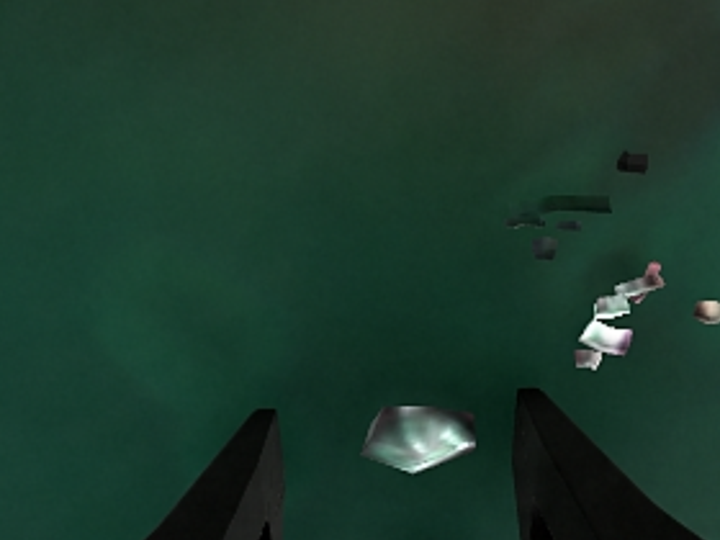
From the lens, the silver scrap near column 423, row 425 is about 11cm away.
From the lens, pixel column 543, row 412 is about 10cm away.
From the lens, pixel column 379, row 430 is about 11cm away.
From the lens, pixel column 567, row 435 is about 10cm away.
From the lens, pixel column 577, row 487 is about 8cm away.
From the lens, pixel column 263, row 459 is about 10cm away.
